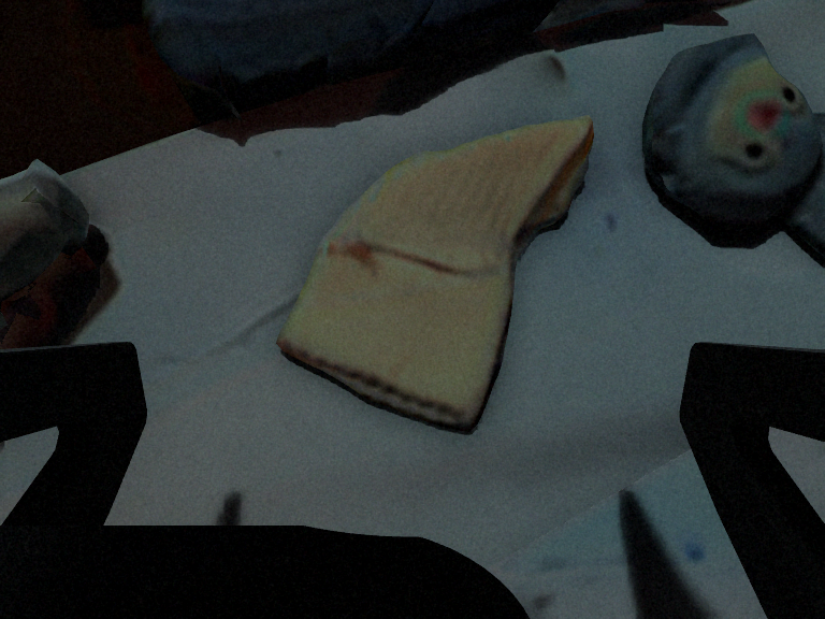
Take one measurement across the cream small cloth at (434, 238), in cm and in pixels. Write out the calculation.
True size ≈ 5.1 cm
Edge pixels: (352, 203), (514, 273)
Apparent size = √((514 − 352)² + (273 − 203)²) = 176 px
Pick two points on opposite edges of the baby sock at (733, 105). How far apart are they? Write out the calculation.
True size ≈ 5.7 cm
Edge pixels: (733, 36), (733, 223)
Apparent size = 223 − 36 = 187 px
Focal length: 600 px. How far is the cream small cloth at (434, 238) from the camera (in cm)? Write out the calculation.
Depth = focal length × true size ÷ apparent size = 600 × 5.1 ÷ 176 = 17.4 cm
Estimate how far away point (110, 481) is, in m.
0.088
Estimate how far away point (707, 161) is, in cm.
16.8
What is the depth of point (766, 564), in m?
0.076
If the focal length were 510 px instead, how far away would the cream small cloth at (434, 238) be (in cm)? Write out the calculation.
Depth = focal length × true size ÷ apparent size = 510 × 5.1 ÷ 176 = 14.8 cm
